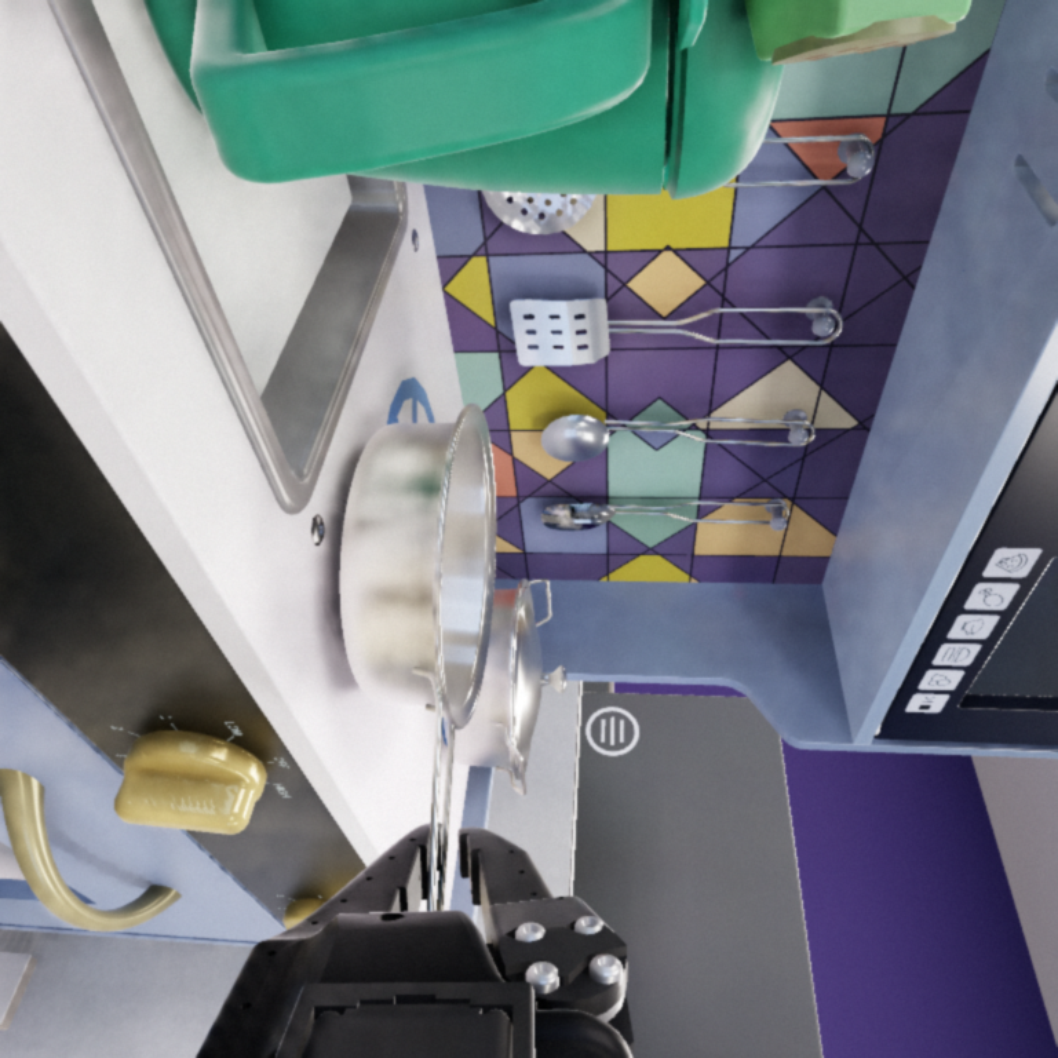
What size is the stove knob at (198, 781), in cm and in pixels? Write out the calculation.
Physical size ≈ 3.8 cm
Edges: (124, 773), (262, 789)
Apparent size = √((262 − 124)² + (789 − 773)²) = 139 px
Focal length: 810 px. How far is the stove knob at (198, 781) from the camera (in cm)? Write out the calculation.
Distance = focal length × physical size / apparent size = 810 × 3.8 / 139 = 22.1 cm
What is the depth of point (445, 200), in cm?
33.7
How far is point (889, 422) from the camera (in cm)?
38.2
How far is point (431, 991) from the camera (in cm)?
10.3
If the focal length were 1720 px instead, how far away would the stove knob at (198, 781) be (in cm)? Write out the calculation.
Distance = focal length × physical size / apparent size = 1720 × 3.8 / 139 = 47.0 cm
